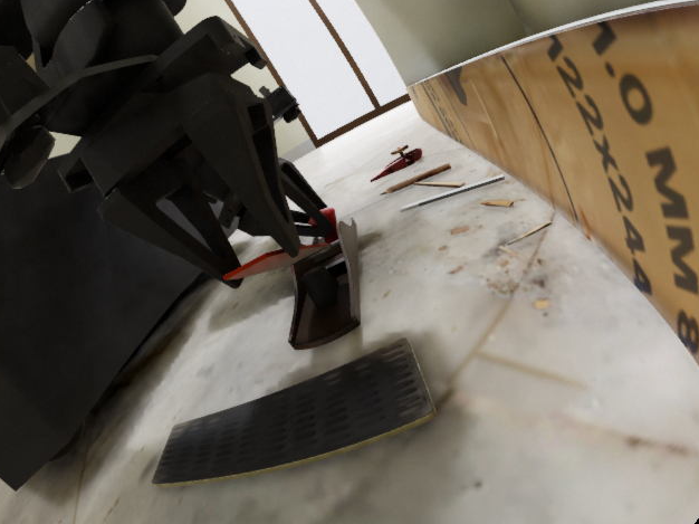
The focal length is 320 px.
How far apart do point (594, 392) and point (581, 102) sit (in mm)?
110

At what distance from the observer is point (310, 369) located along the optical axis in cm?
17.7

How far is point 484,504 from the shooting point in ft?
0.240

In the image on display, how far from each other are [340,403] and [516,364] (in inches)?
3.10

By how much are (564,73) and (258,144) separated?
0.145m

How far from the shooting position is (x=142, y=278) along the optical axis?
0.284 m

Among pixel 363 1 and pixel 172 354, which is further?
pixel 363 1

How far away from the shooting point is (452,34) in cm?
79.4

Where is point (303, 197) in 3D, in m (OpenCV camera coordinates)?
(-0.043, -0.060, 0.288)

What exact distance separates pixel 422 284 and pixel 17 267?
0.305 meters

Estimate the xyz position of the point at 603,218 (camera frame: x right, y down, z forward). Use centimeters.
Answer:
(12.0, -1.8, 11.6)

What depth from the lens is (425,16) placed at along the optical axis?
77.4cm

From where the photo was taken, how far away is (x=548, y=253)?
0.153 metres

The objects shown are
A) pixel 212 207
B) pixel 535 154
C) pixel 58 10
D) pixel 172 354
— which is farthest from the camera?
pixel 212 207

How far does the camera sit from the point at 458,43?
807 millimetres

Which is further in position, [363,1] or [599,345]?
[363,1]

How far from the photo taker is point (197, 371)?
23.9 centimetres
